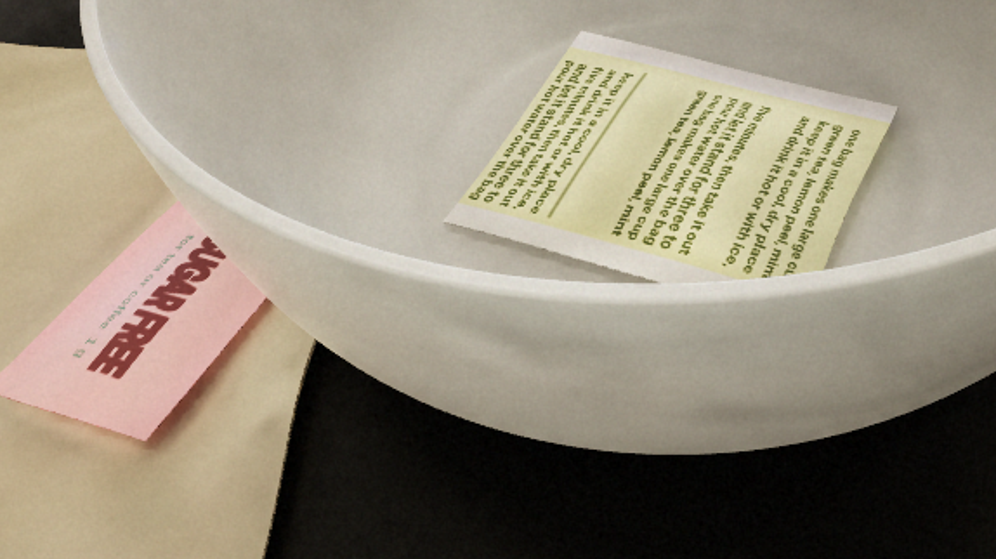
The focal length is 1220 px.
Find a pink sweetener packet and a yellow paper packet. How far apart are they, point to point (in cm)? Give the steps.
Pink sweetener packet: at (148, 349), depth ≈ 20.4 cm
Yellow paper packet: at (667, 183), depth ≈ 20.9 cm
Offset in the image plane ≈ 9.2 cm
Depth offset = 20.9 - 20.4 = 0.5 cm
Straight-line distance = sqrt(offset in the image plane^2 + depth offset^2) = sqrt(9.2^2 + 0.5^2) = 9.2 cm
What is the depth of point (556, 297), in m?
0.120
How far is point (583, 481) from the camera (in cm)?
18.1
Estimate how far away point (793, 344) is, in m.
0.124
